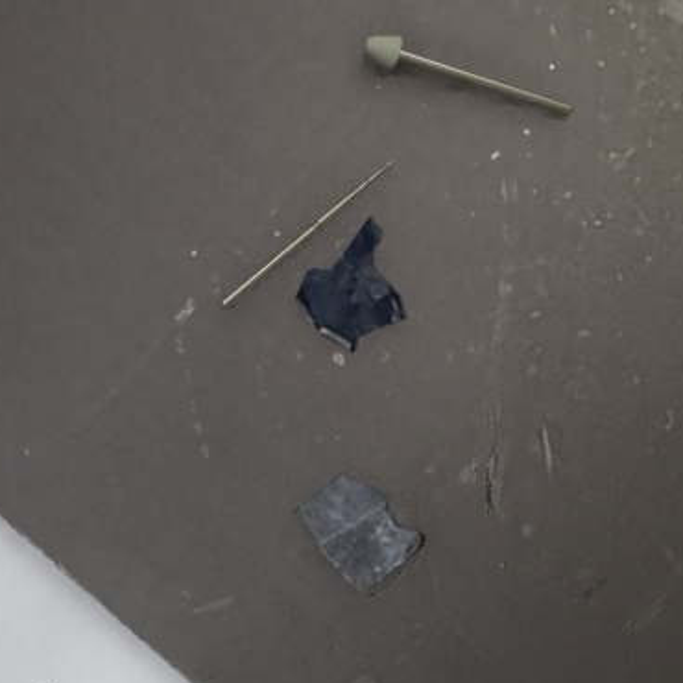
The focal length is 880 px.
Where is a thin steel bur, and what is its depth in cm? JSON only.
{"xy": [261, 274], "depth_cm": 17.9}
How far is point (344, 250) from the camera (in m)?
0.182
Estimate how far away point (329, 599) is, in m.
0.192
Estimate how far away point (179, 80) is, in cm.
17.5
